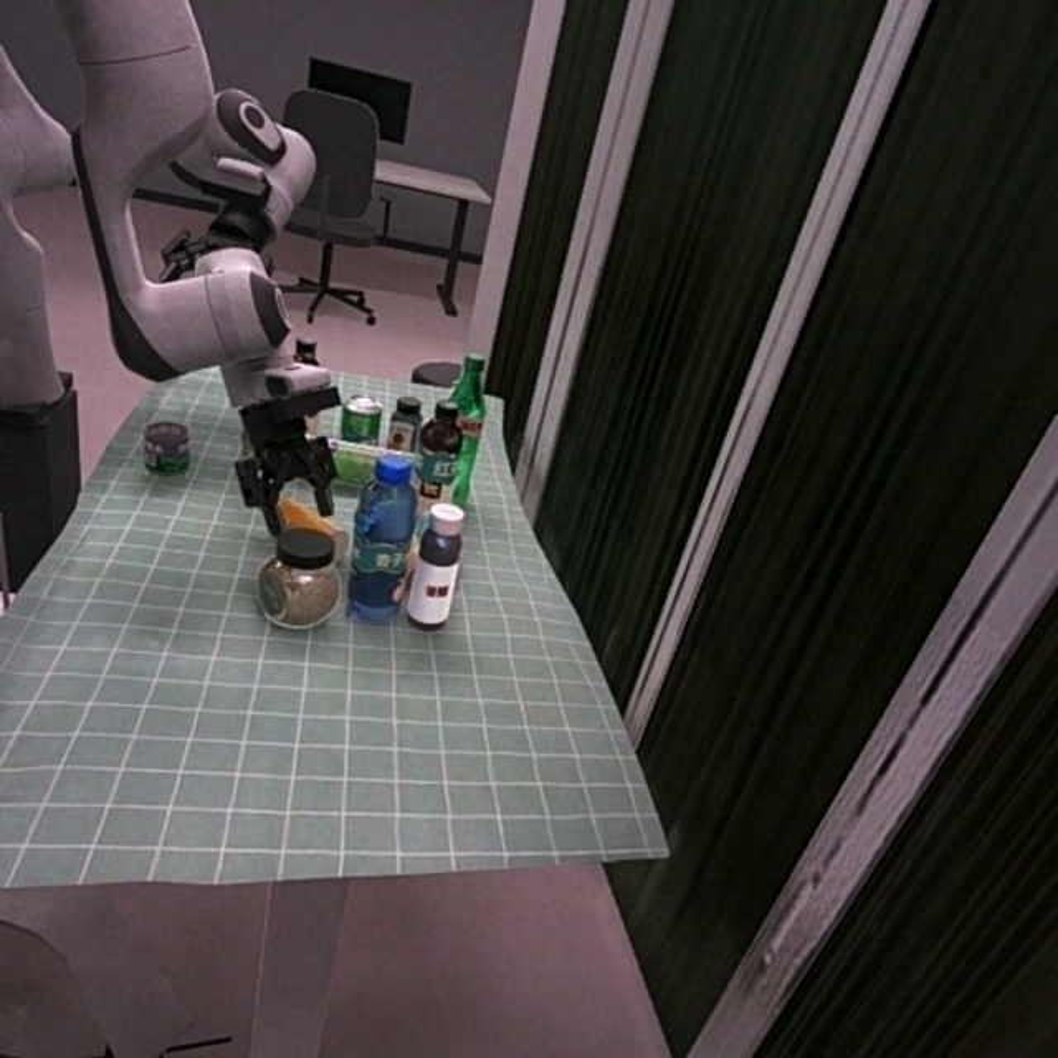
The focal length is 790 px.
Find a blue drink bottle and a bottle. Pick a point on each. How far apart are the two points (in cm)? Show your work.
Blue drink bottle: at (381, 518), depth ≈ 87.1 cm
Bottle: at (435, 564), depth ≈ 90.4 cm
Difference in the image plane ≈ 7.6 cm
Depth difference = 90.4 - 87.1 = 3.3 cm
Straight-line distance = √(difference in the image plane² + depth difference²) = √(7.6² + 3.3²) = 8.3 cm
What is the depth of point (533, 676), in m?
0.920
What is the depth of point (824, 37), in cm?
108.5
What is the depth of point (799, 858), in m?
1.045
